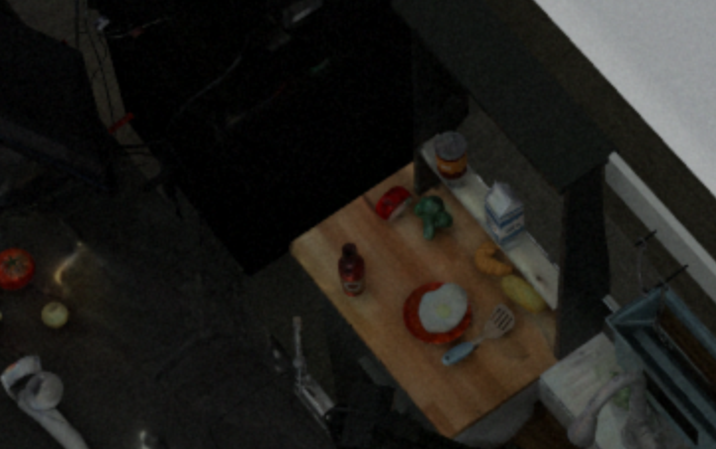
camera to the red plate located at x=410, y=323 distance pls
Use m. about 4.36 metres
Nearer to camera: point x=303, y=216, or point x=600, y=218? point x=600, y=218
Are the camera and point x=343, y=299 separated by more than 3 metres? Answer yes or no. yes
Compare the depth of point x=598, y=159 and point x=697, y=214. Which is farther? point x=697, y=214
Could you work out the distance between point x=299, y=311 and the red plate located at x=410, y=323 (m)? about 0.68 metres
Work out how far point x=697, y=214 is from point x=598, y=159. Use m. about 1.17 metres
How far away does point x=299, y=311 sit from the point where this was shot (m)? about 5.02 metres
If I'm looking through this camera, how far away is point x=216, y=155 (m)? about 4.75 metres
